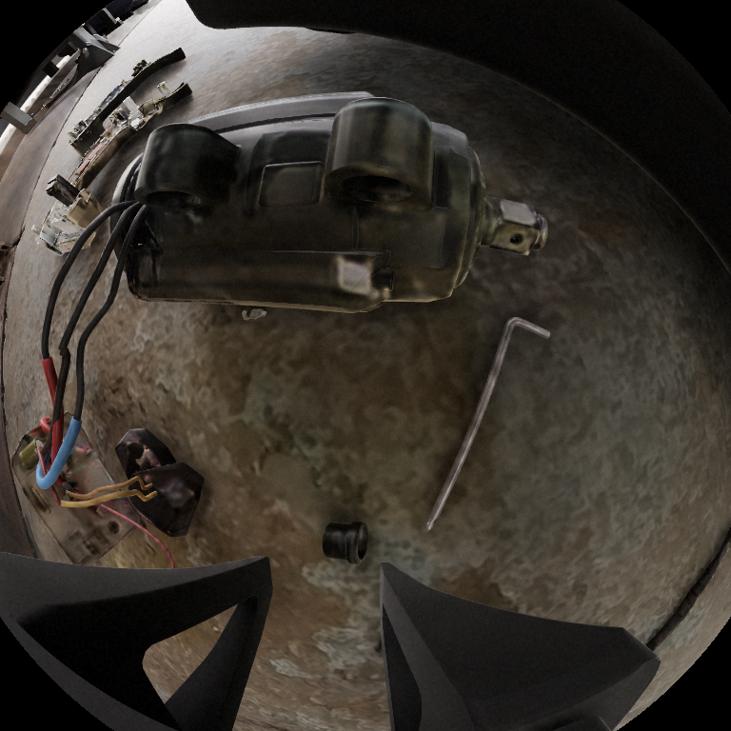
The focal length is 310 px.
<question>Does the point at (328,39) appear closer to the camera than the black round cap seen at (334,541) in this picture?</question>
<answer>no</answer>
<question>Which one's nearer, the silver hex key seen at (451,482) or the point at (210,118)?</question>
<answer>the point at (210,118)</answer>
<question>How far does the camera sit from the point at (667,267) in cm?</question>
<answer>9.8 cm</answer>
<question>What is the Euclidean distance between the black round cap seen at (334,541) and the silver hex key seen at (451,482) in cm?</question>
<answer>4.6 cm</answer>
